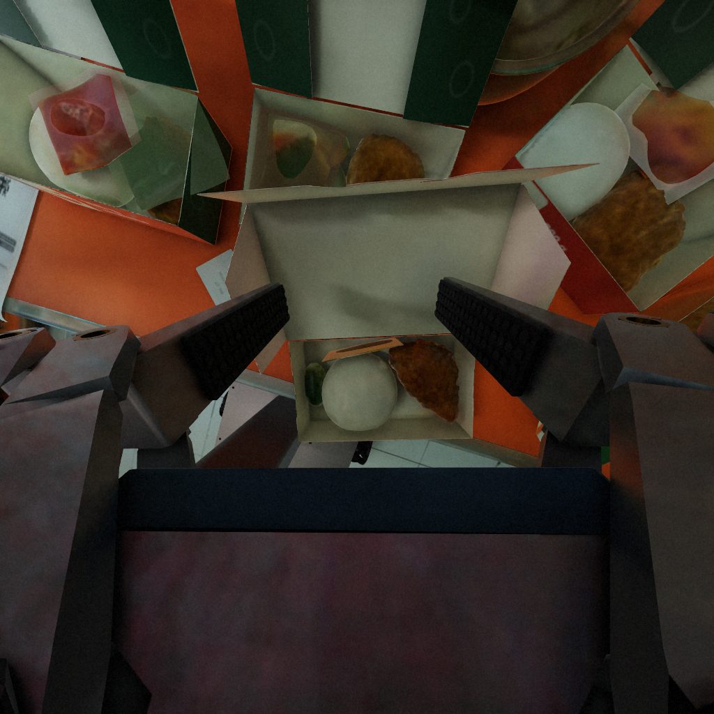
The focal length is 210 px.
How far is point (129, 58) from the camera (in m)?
0.163
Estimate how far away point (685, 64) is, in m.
0.149
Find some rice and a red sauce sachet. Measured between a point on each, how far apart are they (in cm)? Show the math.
Rice: pixel (353, 391), depth ≈ 21.6 cm
Red sauce sachet: pixel (80, 132), depth ≈ 18.7 cm
Difference across the image ≈ 33.2 cm
Depth difference = 21.6 - 18.7 = 2.9 cm
Straight-line distance = √(difference across the image² + depth difference²) = √(33.2² + 2.9²) = 33.3 cm
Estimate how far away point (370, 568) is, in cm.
1.4
